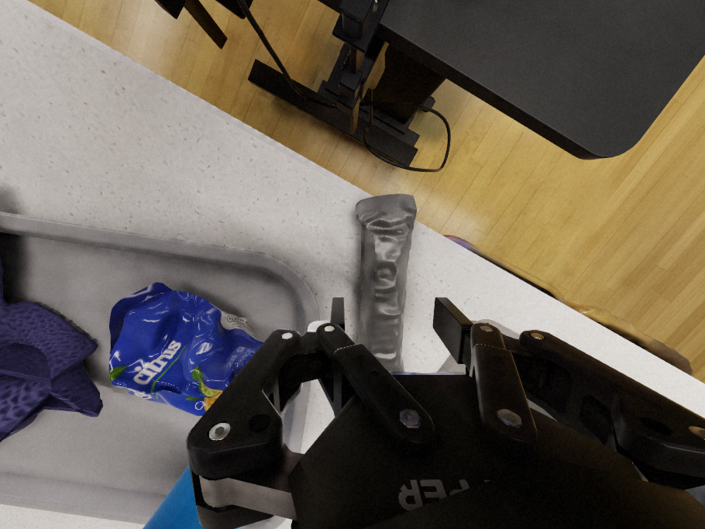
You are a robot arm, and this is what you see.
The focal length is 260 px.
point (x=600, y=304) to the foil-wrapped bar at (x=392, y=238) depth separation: 100.2 centimeters
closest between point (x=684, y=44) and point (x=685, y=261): point (x=684, y=44)
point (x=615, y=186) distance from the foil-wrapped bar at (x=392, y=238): 132.9 centimeters
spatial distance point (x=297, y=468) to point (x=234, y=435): 1.8 centimeters
